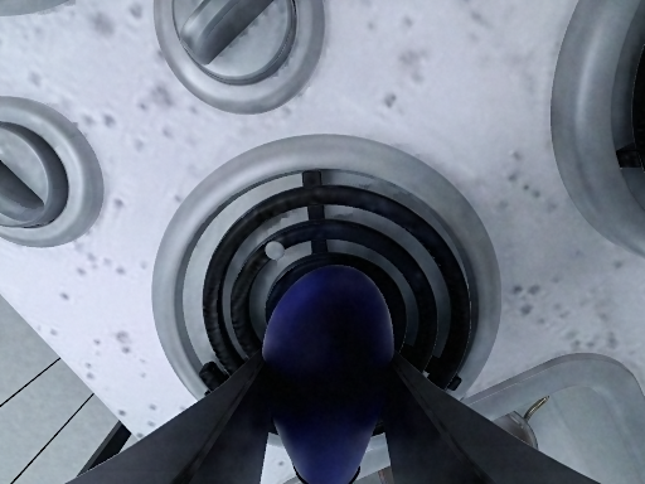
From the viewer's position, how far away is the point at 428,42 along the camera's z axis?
4.27 inches

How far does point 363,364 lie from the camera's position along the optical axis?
84 mm

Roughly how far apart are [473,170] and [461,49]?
0.040m

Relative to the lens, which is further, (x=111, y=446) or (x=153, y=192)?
(x=111, y=446)

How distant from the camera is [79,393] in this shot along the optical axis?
2.950 feet

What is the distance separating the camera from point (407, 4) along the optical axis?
10.6 cm

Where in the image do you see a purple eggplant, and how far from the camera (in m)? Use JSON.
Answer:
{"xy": [329, 432], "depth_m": 0.086}

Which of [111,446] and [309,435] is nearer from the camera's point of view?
[309,435]

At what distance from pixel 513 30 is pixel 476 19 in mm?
12

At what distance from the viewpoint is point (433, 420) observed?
0.061 meters

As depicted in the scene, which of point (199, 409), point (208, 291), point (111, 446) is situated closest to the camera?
point (199, 409)

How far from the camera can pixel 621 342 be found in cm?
13.8

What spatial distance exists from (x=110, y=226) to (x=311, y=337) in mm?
96

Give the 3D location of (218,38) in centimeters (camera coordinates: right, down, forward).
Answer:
(-2.9, -5.8, 9.4)

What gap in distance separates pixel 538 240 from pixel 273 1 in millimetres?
122

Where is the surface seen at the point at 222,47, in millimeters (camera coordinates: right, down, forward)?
(-30, -57, 99)

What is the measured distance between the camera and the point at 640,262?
0.420 feet

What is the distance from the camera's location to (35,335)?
2.789 ft
